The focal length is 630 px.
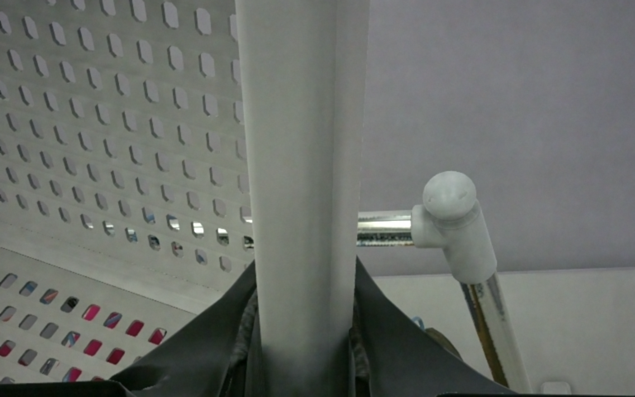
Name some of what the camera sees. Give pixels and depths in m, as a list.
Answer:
- white plastic basket (292,254): 0.078 m

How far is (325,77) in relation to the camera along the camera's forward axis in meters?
0.063

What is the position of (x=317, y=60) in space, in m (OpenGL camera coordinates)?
(0.000, 0.013, -0.061)

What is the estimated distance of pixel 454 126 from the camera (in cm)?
73.6

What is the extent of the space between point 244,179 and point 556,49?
43.3 cm

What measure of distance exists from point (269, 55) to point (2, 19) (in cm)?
84.2

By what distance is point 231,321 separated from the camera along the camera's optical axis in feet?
0.321

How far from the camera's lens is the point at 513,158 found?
74.7 cm

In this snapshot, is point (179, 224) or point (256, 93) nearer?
point (256, 93)

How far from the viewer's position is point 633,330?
29.56 inches

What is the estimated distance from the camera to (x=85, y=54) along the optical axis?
219mm

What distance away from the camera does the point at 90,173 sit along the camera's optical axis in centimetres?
25.6

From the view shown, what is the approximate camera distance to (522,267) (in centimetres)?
86.7

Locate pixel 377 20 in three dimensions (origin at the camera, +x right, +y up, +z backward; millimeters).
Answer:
(63, 188, -667)

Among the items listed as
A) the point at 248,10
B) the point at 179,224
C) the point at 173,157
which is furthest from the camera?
the point at 179,224

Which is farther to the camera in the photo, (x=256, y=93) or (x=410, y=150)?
(x=410, y=150)

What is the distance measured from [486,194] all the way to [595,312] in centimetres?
19.8
